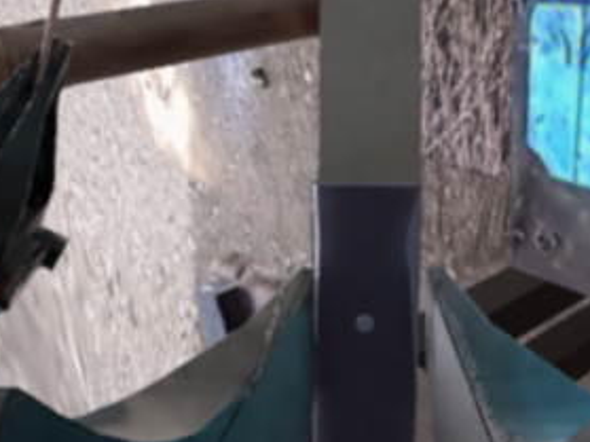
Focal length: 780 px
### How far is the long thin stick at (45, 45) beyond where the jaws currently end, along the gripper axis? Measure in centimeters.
18.5 centimeters

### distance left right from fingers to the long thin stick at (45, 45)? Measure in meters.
0.144 meters left

